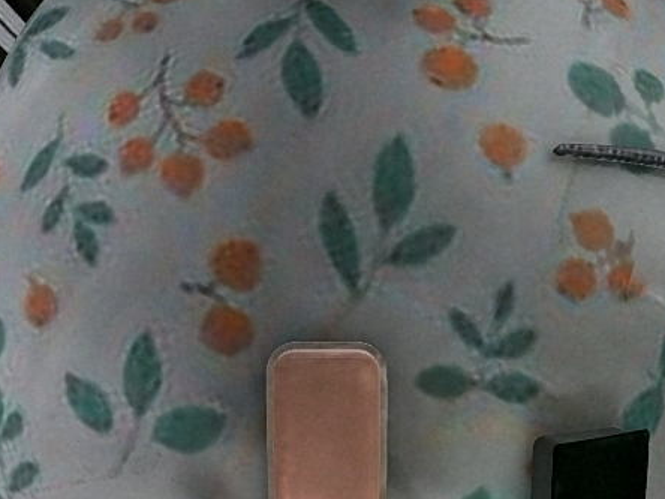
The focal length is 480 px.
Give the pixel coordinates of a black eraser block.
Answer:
(602, 484)

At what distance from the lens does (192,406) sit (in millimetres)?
199

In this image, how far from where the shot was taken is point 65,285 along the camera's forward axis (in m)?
0.210

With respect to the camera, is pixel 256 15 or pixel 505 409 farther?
pixel 256 15

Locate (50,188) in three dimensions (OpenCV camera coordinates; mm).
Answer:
(-146, -34, 220)

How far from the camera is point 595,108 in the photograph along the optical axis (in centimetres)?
22.4

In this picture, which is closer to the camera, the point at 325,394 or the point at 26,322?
the point at 325,394

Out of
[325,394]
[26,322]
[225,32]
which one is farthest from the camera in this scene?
[225,32]

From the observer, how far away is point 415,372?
201mm

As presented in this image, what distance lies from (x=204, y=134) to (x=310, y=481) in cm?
16.3

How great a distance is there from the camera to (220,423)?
198 mm

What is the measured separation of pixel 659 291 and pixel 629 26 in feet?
0.532

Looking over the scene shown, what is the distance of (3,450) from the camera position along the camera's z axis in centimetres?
19.5

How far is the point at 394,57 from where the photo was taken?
0.230 m

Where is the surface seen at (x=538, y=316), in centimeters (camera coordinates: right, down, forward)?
(9.4, 3.0, 20.5)

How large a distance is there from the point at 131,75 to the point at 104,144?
0.040m

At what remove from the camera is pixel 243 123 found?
22.4 centimetres

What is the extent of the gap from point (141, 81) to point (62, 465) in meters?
0.198
